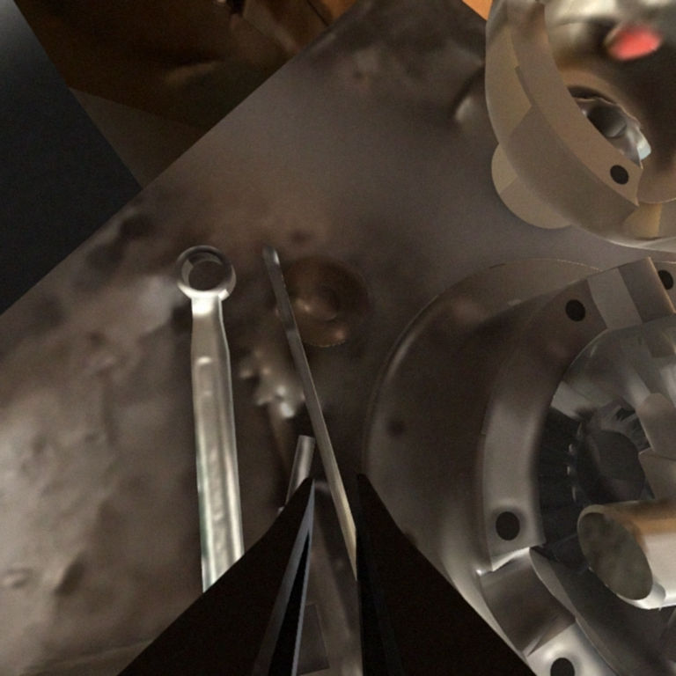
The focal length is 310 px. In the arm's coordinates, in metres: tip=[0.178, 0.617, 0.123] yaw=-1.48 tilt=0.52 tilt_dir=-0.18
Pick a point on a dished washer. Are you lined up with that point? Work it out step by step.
Dished washer: pixel (351, 312)
Spot straight below the gripper: (321, 459)
Error right in the picture ≈ 0.013 m
Error up in the picture ≈ 0.076 m
Picture right, in the arm's axes = (cos(yaw), sin(yaw)) = (cos(-1.48), sin(-1.48)) = (0.091, -0.996)
Picture up, in the arm's axes = (-sin(yaw), cos(yaw)) = (0.996, 0.091)
Move = error right * picture right + error up * picture up = 0.013 * (0.091, -0.996) + 0.076 * (0.996, 0.091) = (0.077, -0.006) m
Target = tip + move = (0.178, 0.617) + (0.077, -0.006) = (0.255, 0.611) m
Distance to move = sqrt(0.077^2 + (-0.006)^2) = 0.077 m
Lined up (within 0.02 m)? 0.077 >= 0.02, so no
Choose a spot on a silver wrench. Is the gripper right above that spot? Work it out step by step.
Silver wrench: pixel (210, 362)
Spot straight below the gripper: (321, 459)
Error right in the picture ≈ -0.054 m
Error up in the picture ≈ 0.045 m
Picture right, in the arm's axes = (cos(yaw), sin(yaw)) = (cos(-1.48), sin(-1.48)) = (0.091, -0.996)
Picture up, in the arm's axes = (-sin(yaw), cos(yaw)) = (0.996, 0.091)
Move = error right * picture right + error up * picture up = -0.054 * (0.091, -0.996) + 0.045 * (0.996, 0.091) = (0.040, 0.058) m
Target = tip + move = (0.178, 0.617) + (0.040, 0.058) = (0.218, 0.675) m
Distance to move = sqrt(0.040^2 + 0.058^2) = 0.070 m
Lined up (within 0.02 m)? 0.070 >= 0.02, so no
